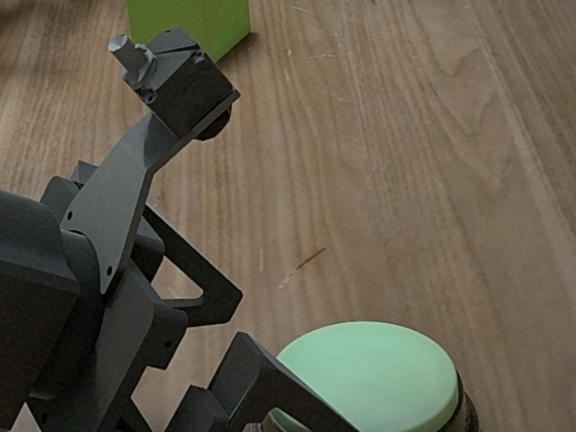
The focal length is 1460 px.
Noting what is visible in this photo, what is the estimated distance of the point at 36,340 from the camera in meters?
0.448

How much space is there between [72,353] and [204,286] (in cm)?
11.8

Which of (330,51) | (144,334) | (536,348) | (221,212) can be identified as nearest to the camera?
(144,334)

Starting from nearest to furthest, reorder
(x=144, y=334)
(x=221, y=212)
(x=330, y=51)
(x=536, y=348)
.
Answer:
(x=144, y=334) < (x=536, y=348) < (x=221, y=212) < (x=330, y=51)

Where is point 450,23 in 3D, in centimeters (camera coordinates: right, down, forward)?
(9.9, -11.8, 90.0)

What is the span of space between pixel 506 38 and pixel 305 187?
20.1 centimetres

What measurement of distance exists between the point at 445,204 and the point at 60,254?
0.994 ft

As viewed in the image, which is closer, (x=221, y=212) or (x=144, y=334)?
(x=144, y=334)

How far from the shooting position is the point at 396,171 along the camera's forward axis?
752 millimetres

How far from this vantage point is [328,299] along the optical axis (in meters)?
0.659

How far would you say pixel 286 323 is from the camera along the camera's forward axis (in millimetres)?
646

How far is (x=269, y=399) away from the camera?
0.458 metres

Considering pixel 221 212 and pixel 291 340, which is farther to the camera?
pixel 221 212

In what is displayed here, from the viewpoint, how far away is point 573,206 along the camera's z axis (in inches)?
28.08

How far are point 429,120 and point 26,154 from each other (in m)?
0.220

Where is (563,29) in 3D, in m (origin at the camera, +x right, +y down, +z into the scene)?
(0.164, -0.111, 0.882)

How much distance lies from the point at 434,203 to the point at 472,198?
0.019 m

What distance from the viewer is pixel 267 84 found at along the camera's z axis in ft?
2.776

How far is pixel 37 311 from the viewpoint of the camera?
17.46 inches

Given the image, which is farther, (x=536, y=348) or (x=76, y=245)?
(x=536, y=348)

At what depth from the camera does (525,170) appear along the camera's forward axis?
0.745 m

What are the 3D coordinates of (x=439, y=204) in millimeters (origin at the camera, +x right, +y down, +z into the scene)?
(74, -6, 722)

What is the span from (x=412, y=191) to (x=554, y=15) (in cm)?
22.2
